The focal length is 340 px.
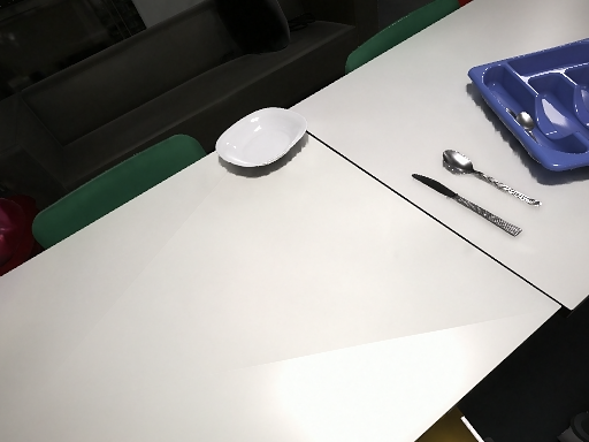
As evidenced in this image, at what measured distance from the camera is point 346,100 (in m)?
0.883

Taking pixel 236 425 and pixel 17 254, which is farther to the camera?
pixel 17 254

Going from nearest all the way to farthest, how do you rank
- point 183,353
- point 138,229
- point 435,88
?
point 183,353 < point 138,229 < point 435,88

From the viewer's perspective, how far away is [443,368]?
429 mm

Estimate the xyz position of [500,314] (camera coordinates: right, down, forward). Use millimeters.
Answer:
(276, 125, 453)

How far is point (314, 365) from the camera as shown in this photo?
18.59 inches

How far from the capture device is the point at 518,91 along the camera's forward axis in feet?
2.272

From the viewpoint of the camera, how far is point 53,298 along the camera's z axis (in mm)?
688

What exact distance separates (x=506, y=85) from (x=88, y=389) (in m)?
0.978

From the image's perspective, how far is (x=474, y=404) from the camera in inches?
39.66

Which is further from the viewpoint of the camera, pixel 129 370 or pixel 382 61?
pixel 382 61

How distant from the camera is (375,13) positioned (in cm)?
201.4

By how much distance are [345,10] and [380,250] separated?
1938 millimetres

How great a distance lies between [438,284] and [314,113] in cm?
55.8

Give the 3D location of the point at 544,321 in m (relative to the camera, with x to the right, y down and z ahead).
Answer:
(0.320, 0.129, 0.435)

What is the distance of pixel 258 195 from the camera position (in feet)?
2.408

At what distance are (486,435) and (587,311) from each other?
1.733ft
